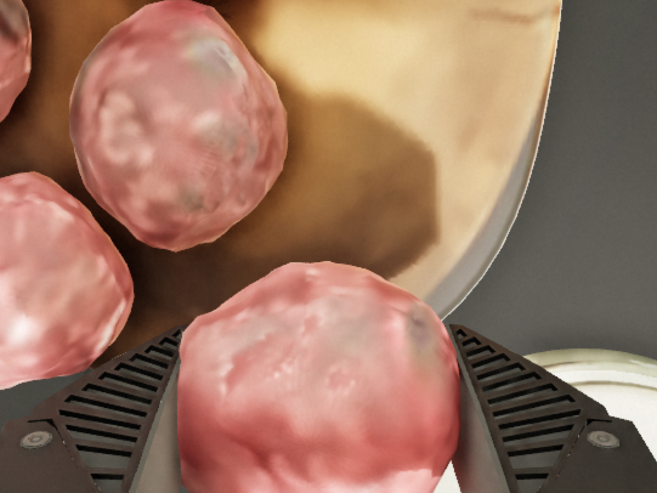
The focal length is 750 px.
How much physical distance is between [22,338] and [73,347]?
1.7cm

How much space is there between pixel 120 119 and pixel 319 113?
0.067 meters

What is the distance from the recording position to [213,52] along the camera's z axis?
0.196 metres

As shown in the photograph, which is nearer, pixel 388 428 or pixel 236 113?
pixel 388 428

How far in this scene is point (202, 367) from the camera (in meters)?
0.158

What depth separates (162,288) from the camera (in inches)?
9.83

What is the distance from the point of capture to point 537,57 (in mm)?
226

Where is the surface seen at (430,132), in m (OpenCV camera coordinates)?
(0.031, -0.035, 0.233)

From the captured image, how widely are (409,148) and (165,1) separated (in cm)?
8.4

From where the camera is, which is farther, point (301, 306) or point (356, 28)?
point (356, 28)

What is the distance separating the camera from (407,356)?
15.3 cm

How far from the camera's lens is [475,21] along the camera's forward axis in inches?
8.92

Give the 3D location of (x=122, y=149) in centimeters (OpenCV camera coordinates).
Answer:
(-5.3, -2.5, 19.2)

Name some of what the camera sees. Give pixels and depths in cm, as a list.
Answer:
- meatball (323, 366): 15.1 cm

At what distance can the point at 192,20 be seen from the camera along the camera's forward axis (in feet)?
0.656

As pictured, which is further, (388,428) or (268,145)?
(268,145)

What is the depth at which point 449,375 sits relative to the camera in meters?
0.160

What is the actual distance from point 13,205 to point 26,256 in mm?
16
